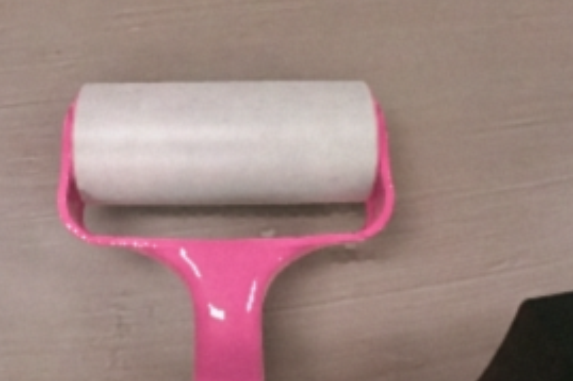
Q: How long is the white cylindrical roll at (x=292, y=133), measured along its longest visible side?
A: 99 mm.
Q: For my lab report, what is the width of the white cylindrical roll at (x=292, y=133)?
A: 41 mm.
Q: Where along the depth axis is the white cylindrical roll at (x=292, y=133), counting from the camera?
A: 190 mm.
